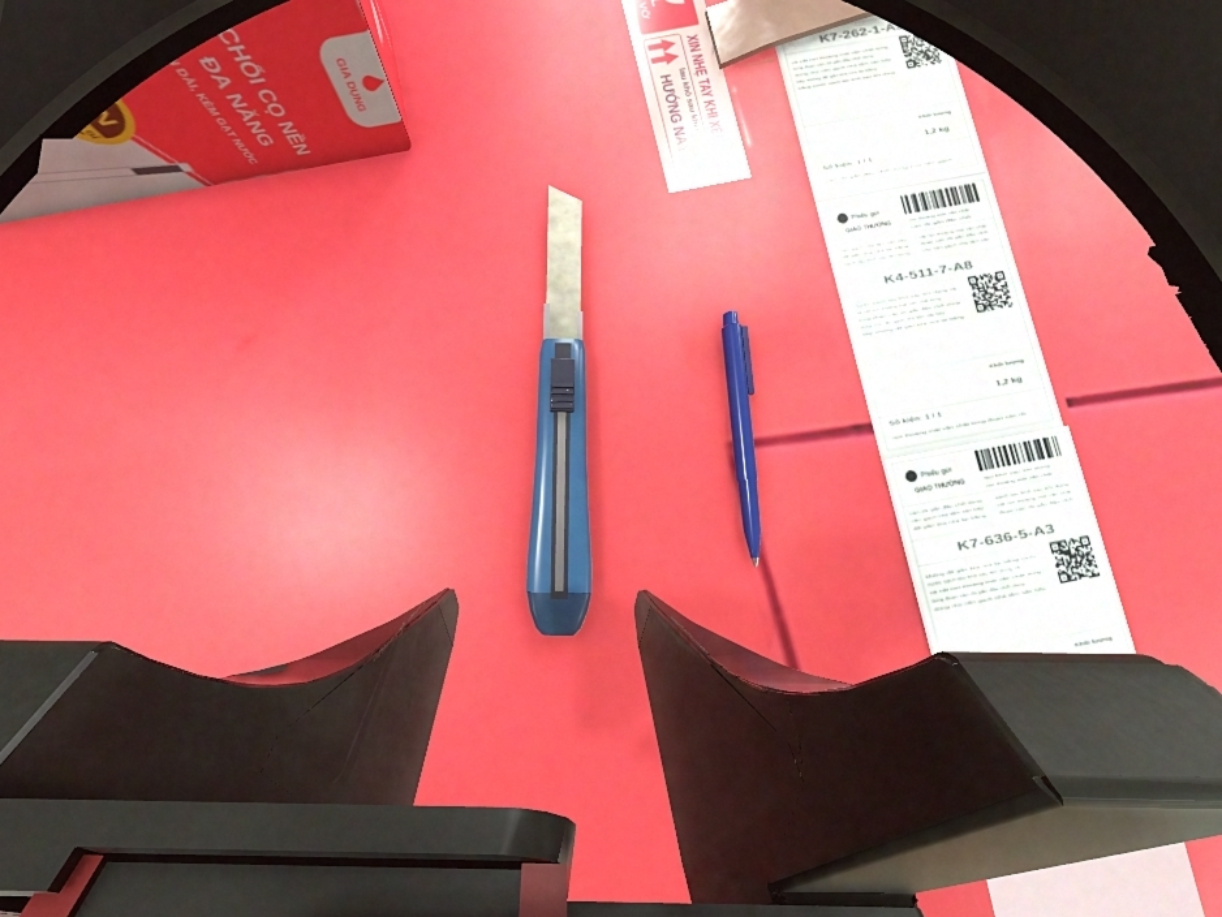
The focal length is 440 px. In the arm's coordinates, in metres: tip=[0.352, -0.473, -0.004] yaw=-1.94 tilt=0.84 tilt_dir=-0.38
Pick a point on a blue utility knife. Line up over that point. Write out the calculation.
Blue utility knife: pixel (567, 575)
Where the gripper would land: (547, 570)
Offset right in the image ≈ 0.010 m
Offset up in the image ≈ -0.003 m
Image right, in the arm's axes = (cos(yaw), sin(yaw)) = (cos(-1.94), sin(-1.94)) = (-0.361, -0.933)
Image up, in the arm's axes = (-sin(yaw), cos(yaw)) = (0.933, -0.361)
Move = offset right × image right + offset up × image up = 0.010 × (-0.361, -0.933) + (-0.003) × (0.933, -0.361) = (-0.006, -0.008) m
Target = tip + move = (0.352, -0.473) + (-0.006, -0.008) = (0.346, -0.481) m
Distance to move = √((-0.006)² + (-0.008)²) = 0.010 m
Already lined up (within 0.02 m)? 0.010 < 0.02, so yes
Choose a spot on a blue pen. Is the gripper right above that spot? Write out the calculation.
Blue pen: pixel (739, 394)
Where the gripper would land: (547, 570)
Offset right in the image ≈ 0.099 m
Offset up in the image ≈ 0.092 m
Image right, in the arm's axes = (cos(yaw), sin(yaw)) = (cos(-1.94), sin(-1.94)) = (-0.361, -0.933)
Image up, in the arm's axes = (-sin(yaw), cos(yaw)) = (0.933, -0.361)
Move = offset right × image right + offset up × image up = 0.099 × (-0.361, -0.933) + 0.092 × (0.933, -0.361) = (0.050, -0.126) m
Target = tip + move = (0.352, -0.473) + (0.050, -0.126) = (0.402, -0.599) m
Distance to move = √(0.050² + (-0.126)²) = 0.136 m
Lined up (within 0.02 m)? 0.136 ≥ 0.02, so no
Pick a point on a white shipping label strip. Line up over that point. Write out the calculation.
White shipping label strip: pixel (977, 580)
Where the gripper would land: (547, 570)
Offset right in the image ≈ 0.224 m
Offset up in the image ≈ -0.005 m
Image right, in the arm's axes = (cos(yaw), sin(yaw)) = (cos(-1.94), sin(-1.94)) = (-0.361, -0.933)
Image up, in the arm's axes = (-sin(yaw), cos(yaw)) = (0.933, -0.361)
Move = offset right × image right + offset up × image up = 0.224 × (-0.361, -0.933) + (-0.005) × (0.933, -0.361) = (-0.086, -0.207) m
Target = tip + move = (0.352, -0.473) + (-0.086, -0.207) = (0.266, -0.680) m
Distance to move = √((-0.086)² + (-0.207)²) = 0.224 m
Already lined up (within 0.02 m)? 0.224 ≥ 0.02, so no
